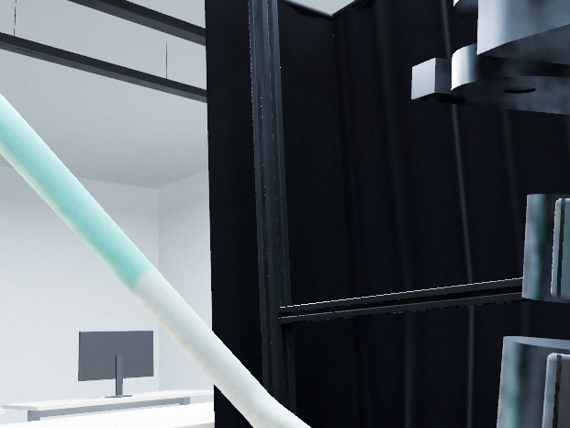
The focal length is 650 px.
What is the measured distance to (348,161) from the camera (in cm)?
207.8

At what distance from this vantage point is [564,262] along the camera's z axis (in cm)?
13.3

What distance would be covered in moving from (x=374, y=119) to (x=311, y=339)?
706 millimetres

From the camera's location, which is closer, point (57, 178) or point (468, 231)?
point (57, 178)

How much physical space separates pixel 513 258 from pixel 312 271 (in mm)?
595

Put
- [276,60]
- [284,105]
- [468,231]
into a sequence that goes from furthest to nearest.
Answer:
1. [284,105]
2. [276,60]
3. [468,231]

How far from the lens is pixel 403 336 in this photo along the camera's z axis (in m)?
1.849

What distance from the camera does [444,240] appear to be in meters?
1.764

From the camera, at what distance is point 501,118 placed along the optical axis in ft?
5.478

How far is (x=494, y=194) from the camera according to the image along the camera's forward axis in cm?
166.4

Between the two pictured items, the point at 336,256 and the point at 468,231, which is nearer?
the point at 468,231

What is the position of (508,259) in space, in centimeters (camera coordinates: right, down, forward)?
(56.2, 11.4, 162.1)

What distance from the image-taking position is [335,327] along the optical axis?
1.956 metres

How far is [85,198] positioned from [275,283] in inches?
59.12

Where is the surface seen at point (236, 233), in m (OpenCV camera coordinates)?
(-0.136, 0.055, 1.803)

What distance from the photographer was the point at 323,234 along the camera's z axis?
6.569 feet

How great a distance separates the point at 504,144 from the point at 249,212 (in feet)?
2.345
